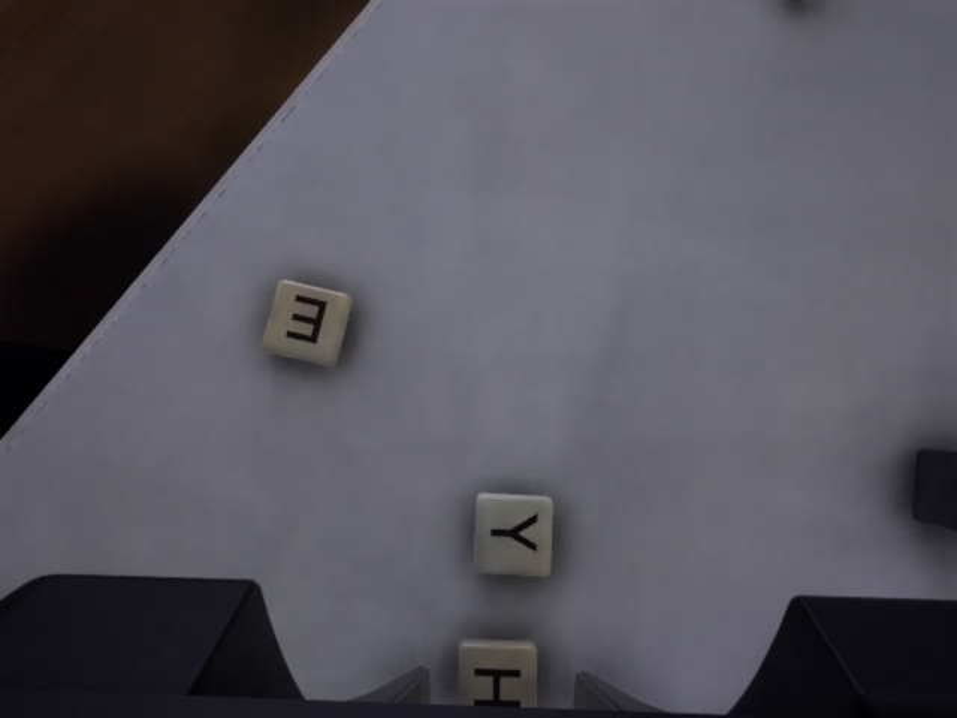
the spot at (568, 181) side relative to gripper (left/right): right
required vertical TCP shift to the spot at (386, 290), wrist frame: 77 mm up
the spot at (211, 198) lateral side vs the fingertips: left
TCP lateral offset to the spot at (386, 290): 31 mm to the left
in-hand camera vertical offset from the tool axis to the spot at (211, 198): 97 mm up
